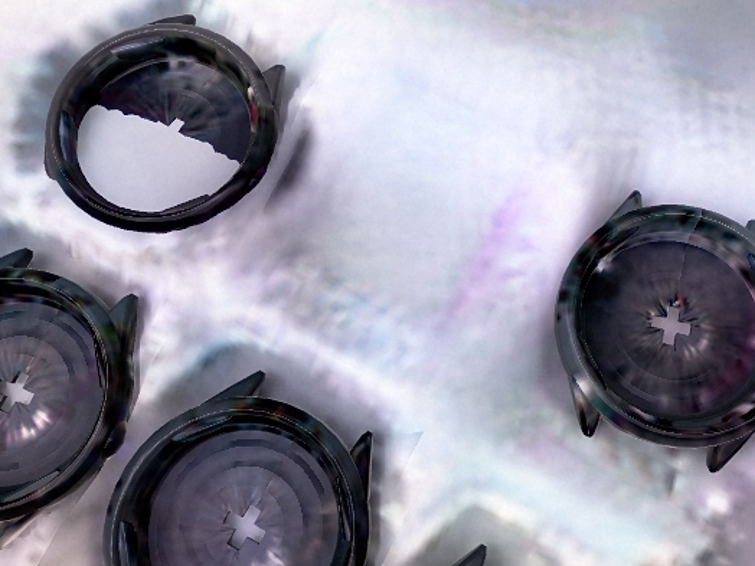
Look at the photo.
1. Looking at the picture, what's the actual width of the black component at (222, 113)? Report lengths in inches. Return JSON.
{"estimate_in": 1.8}
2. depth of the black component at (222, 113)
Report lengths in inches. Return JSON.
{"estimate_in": 6.0}
